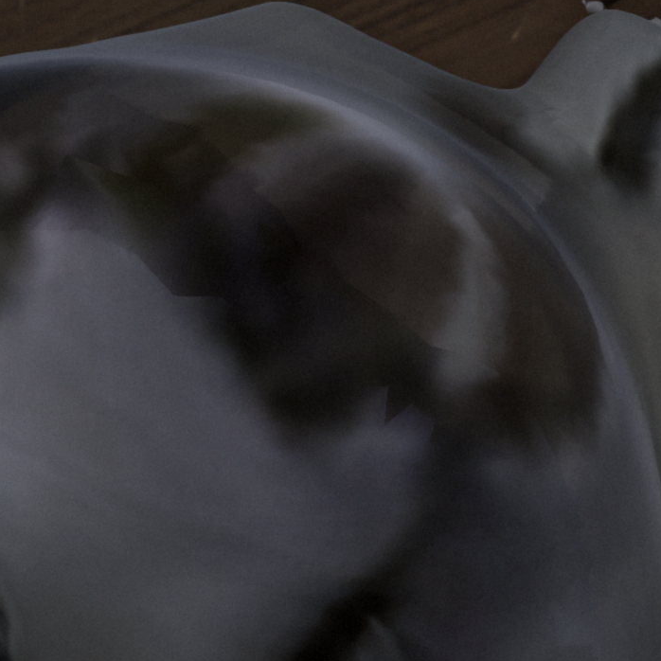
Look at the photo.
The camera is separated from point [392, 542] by 2 inches.
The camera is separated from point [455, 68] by 7 inches.
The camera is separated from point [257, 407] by 2 inches.
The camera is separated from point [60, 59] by 3 inches.
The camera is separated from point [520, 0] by 7 inches.
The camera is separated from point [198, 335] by 2 inches.
